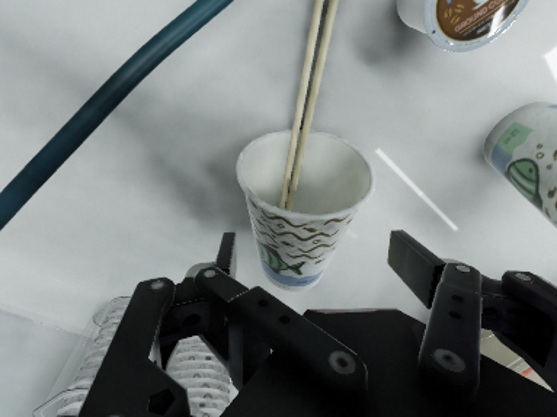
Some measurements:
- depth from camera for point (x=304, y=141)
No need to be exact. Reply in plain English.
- Point (x=304, y=141) sits 21 centimetres from the camera.
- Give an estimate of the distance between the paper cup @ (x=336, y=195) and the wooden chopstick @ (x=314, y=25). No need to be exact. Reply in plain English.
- Straight-line distance, the paper cup @ (x=336, y=195) to the wooden chopstick @ (x=314, y=25): 12 centimetres.
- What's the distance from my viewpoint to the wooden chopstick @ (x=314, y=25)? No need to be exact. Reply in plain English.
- Measured from the camera, the wooden chopstick @ (x=314, y=25) is 16 centimetres away.
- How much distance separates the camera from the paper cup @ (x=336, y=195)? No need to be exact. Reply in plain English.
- The range from the camera to the paper cup @ (x=336, y=195) is 23 centimetres.
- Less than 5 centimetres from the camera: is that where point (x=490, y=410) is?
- no
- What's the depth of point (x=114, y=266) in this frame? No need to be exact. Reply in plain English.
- The camera sees point (x=114, y=266) at a depth of 30 centimetres.
